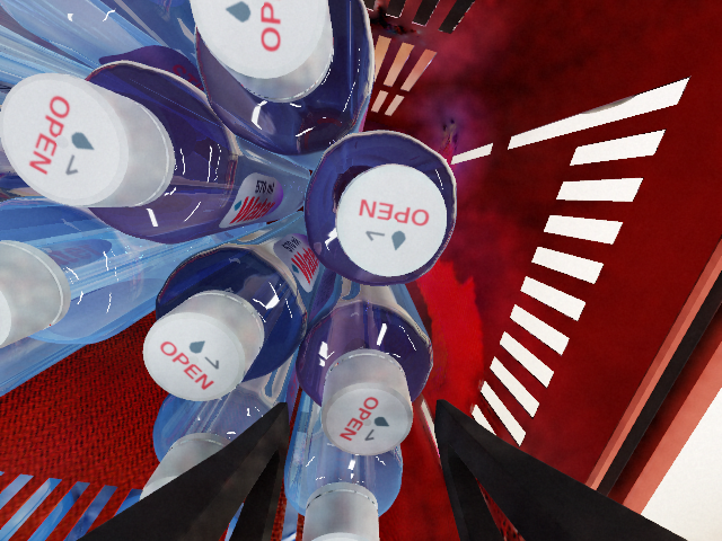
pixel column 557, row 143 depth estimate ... 0.129 m.
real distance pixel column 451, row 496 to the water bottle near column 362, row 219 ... 0.088 m.
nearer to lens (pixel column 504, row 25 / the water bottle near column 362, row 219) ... The water bottle near column 362, row 219.
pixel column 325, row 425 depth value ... 0.100 m.
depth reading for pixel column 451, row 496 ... 0.091 m.
